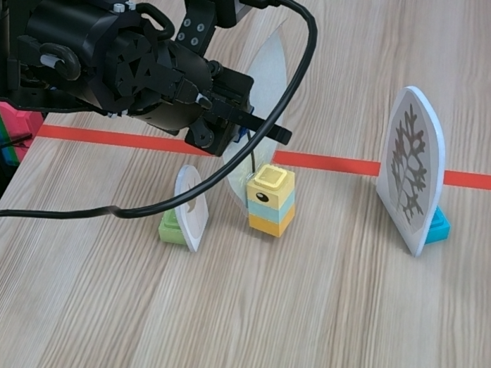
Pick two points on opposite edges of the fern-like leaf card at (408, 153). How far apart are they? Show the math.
True size ≈ 15.5 cm
Edges: (404, 87), (416, 256)
Apparent size = √((416 − 404)² + (256 − 87)²) = 169 px
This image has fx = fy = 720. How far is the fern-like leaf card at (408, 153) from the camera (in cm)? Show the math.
Depth = focal length × true size / apparent size = 720 × 15.5 / 169 = 66.0 cm
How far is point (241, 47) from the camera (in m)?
0.889
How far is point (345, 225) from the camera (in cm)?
69.4
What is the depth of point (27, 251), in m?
0.722
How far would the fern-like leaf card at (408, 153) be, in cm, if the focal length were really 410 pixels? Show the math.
Depth = focal length × true size / apparent size = 410 × 15.5 / 169 = 37.6 cm
